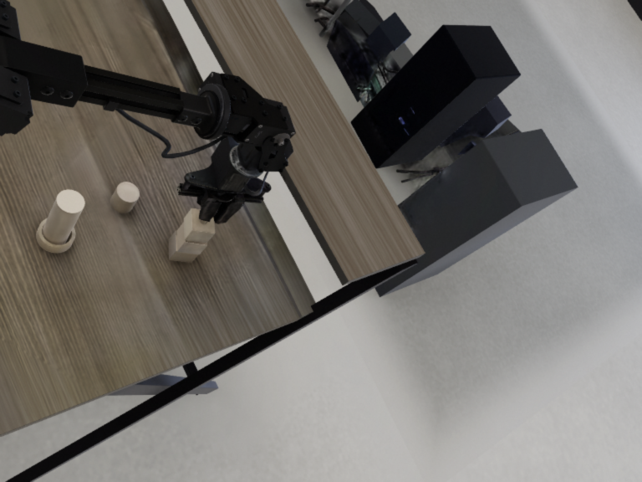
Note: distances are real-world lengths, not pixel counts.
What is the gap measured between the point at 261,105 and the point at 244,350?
43.0cm

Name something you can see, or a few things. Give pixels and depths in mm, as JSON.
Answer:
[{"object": "square block", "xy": [191, 234], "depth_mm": 750}, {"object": "pale ring", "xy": [64, 246], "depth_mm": 722}, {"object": "short pale cylinder", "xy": [119, 202], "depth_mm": 777}, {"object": "thick pale cylinder", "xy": [67, 212], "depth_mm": 663}]

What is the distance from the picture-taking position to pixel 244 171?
0.648 m

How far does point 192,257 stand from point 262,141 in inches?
10.04

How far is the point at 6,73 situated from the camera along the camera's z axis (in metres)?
0.416

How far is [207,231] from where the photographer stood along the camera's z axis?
0.751m

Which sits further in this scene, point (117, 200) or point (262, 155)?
point (117, 200)

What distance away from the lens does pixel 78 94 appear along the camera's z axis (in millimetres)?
468

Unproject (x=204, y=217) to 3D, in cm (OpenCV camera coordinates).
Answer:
(-13.3, -2.6, 71.8)

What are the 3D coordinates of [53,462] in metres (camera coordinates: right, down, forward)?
(-0.422, 0.348, 0.988)

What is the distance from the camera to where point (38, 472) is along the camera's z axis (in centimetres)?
99.5

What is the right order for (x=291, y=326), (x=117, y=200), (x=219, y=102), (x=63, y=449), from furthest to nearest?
1. (x=63, y=449)
2. (x=291, y=326)
3. (x=117, y=200)
4. (x=219, y=102)

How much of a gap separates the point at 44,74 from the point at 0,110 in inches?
1.92

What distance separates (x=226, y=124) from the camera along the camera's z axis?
0.547 m

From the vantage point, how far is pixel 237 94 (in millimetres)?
570

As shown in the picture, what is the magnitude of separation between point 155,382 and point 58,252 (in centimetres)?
24.7

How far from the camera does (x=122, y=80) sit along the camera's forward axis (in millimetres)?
495

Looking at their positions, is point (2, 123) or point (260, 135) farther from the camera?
point (260, 135)
